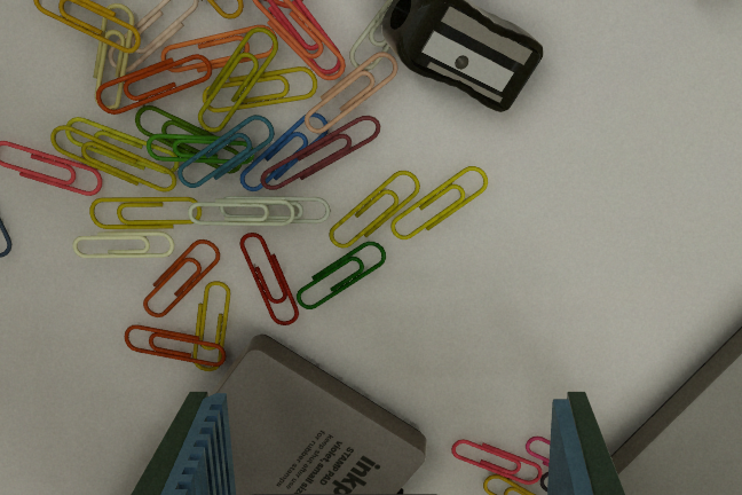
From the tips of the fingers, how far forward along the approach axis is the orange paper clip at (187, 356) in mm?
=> 70 mm
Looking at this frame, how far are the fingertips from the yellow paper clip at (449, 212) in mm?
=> 76 mm
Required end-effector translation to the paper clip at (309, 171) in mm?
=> 23 mm left, 35 mm up, 71 mm forward
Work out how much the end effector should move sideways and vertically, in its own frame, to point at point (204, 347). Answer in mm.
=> 55 mm left, 17 mm down
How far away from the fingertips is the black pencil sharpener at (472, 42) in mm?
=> 92 mm
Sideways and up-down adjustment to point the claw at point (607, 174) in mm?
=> 54 mm right, 33 mm up
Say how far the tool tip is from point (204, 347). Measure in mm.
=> 92 mm
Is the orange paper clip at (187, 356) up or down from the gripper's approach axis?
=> down
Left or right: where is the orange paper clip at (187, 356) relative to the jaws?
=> left
